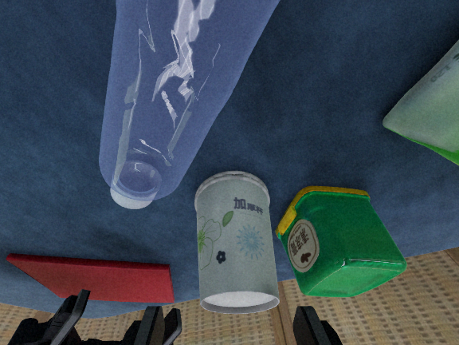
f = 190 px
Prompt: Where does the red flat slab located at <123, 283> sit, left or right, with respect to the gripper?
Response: Left.

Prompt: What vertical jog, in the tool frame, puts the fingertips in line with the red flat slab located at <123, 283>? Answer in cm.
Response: 19.8 cm down.

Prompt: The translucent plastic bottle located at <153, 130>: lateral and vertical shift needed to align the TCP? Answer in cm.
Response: 3.4 cm left, 9.4 cm up.

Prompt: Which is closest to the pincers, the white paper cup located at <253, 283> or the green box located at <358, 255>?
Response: The white paper cup.

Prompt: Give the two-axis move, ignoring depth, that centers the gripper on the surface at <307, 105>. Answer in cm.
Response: 5.5 cm right, 10.1 cm up.

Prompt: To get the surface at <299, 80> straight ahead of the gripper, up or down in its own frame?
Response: Up.

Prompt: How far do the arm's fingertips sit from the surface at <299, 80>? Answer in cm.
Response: 14.1 cm.

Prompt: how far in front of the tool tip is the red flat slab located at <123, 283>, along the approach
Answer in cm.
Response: 17.0 cm.

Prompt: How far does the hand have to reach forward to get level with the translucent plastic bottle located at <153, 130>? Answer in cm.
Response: 1.7 cm.

